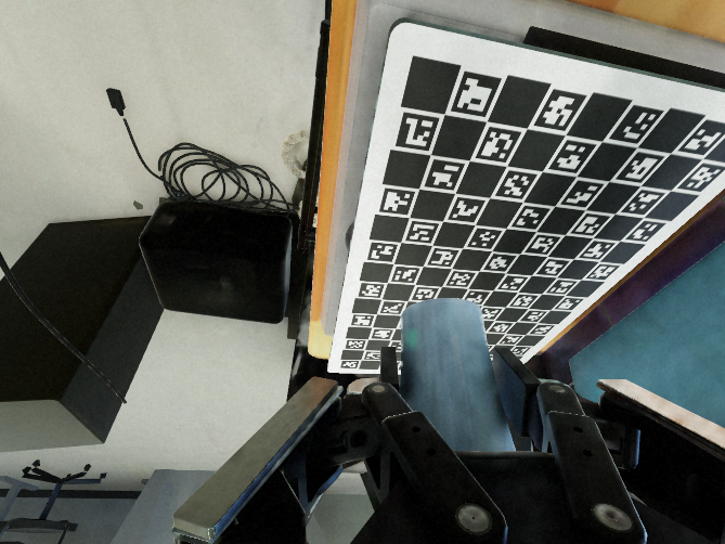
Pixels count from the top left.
Looking through the camera, the checkered marker board at 580,177 is about 180mm away.
Along the camera's viewing axis, the black case at 189,269 is 941mm out.
The distance between the lens and the spot at pixel 347,138 is 203mm.
Going straight from the checkered marker board at 580,177 to the spot at pixel 396,497 covers 178mm.
The estimated depth of the spot at pixel 393,384 from the camera is 126mm.
When the spot at pixel 414,401 and the spot at pixel 396,497 are compared by camera distance, the farther is the spot at pixel 414,401.
